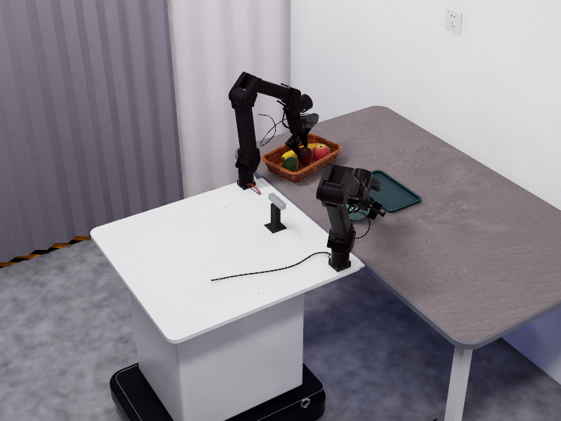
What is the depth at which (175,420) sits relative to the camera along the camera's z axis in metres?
2.886

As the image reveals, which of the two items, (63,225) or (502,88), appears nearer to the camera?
(502,88)

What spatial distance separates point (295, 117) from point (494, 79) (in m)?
0.765

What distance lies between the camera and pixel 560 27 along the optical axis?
272.2cm

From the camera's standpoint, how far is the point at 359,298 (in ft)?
12.230

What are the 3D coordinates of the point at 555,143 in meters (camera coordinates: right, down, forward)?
(0.984, -0.241, 2.902)

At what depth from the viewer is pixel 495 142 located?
3.164 m

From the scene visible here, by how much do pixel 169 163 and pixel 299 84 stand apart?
816 mm

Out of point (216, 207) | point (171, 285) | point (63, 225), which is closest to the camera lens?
point (171, 285)

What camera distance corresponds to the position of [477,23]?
304.6cm

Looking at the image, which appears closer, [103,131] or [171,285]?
[171,285]

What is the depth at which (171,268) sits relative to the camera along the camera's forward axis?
8.794 feet

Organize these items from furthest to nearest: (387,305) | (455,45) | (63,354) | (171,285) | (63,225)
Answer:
(63,225) → (387,305) → (63,354) → (455,45) → (171,285)

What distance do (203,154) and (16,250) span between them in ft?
3.511

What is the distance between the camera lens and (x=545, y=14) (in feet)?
9.051

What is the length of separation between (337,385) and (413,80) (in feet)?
4.353

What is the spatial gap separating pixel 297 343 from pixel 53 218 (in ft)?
5.354

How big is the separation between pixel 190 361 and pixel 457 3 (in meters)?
1.678

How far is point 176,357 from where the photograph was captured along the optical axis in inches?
103.97

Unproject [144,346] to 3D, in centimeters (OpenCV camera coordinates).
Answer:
(-49.4, 49.4, 294.8)

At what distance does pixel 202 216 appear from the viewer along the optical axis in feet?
9.638

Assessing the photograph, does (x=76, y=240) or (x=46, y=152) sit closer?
(x=46, y=152)

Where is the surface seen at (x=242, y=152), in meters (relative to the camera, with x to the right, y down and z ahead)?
(-0.144, -0.220, 3.034)
